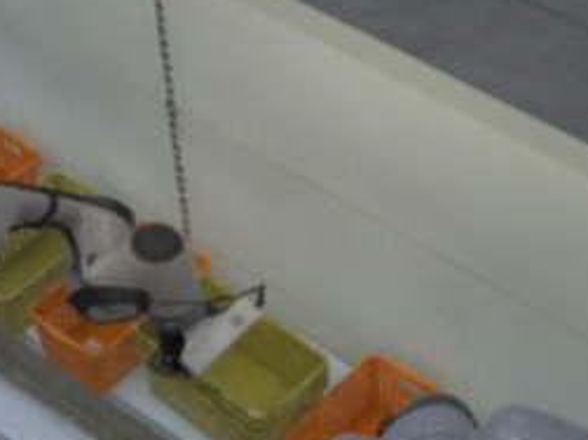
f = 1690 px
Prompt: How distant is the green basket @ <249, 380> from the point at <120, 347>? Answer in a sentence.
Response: The segment joining the point at <120, 347> and the green basket @ <249, 380> has a length of 0.21 metres.

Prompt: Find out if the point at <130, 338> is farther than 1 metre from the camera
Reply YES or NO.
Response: YES

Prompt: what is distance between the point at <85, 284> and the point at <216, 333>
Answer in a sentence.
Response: Measured point to point, the point at <85, 284> and the point at <216, 333> are 0.22 metres apart.

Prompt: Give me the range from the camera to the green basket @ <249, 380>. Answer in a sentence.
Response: From where the picture was taken, the green basket @ <249, 380> is about 2.73 metres away.

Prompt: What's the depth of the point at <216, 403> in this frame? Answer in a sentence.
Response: The distance from the camera to the point at <216, 403> comes out to 2.60 metres.

